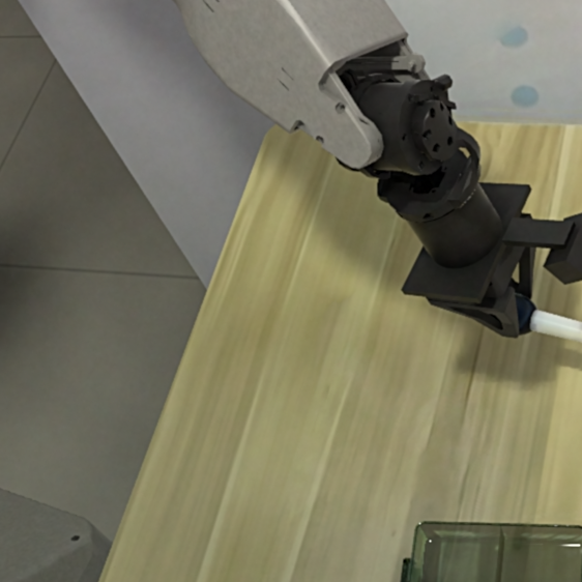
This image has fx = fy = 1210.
Prompt: Depth reading at the spot at 108,291?
A. 2.20 metres B. 1.06 metres
Response: A.

Prompt: is the spot at 71,255 further away than 4.2 metres from cam
A. Yes B. No
Response: B.

Prompt: Of the two, the spot at 91,572 and the spot at 68,209, which is closest to the camera?
A. the spot at 91,572 B. the spot at 68,209
Response: A.

Prompt: Which of the two, the spot at 269,79 or the spot at 162,254, is further from the camera?
A. the spot at 162,254 B. the spot at 269,79
Response: A.

Prompt: What depth does the camera see the spot at 169,255 at?
A. 2.20 metres B. 1.03 metres
Response: A.

Prompt: Give the 3D distance separating the spot at 269,79 and the spot at 169,255.
A. 5.54 metres B. 1.43 metres C. 2.82 metres
Response: B.

